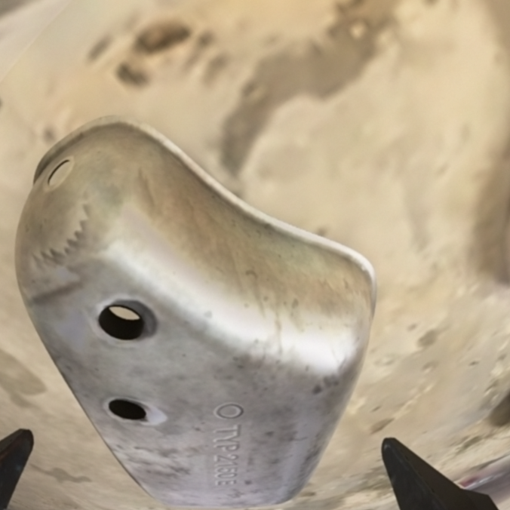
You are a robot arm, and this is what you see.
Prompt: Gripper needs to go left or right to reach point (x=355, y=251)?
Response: Right.

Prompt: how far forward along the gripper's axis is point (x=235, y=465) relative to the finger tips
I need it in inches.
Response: Around 0.5 inches.

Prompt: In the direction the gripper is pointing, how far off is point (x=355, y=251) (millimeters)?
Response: Around 23 millimeters.

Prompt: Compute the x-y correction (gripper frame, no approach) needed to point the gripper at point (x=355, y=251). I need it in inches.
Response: 1.8 inches right / 1.9 inches up.

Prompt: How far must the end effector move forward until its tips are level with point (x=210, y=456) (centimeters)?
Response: Around 0.9 centimeters.

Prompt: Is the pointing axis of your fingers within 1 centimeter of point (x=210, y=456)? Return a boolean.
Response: False

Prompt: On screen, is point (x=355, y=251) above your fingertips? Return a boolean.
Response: True.

